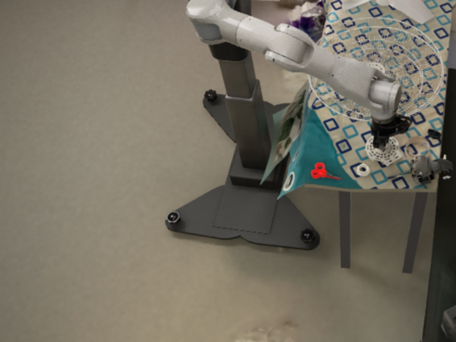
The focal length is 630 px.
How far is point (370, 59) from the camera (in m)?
2.282
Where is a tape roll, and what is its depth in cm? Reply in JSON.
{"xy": [418, 139], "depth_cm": 210.2}
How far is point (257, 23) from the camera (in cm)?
176.1
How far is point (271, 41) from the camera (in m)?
1.728
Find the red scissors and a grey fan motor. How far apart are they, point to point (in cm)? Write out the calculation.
Red scissors: pixel (321, 171), depth ≈ 206.6 cm
Grey fan motor: pixel (425, 171), depth ≈ 195.8 cm
Offset across the image ≈ 31.9 cm
Depth offset = 206.6 − 195.8 = 10.8 cm
Distance = √(offset across the image² + depth offset²) = √(31.9² + 10.8²) = 33.7 cm
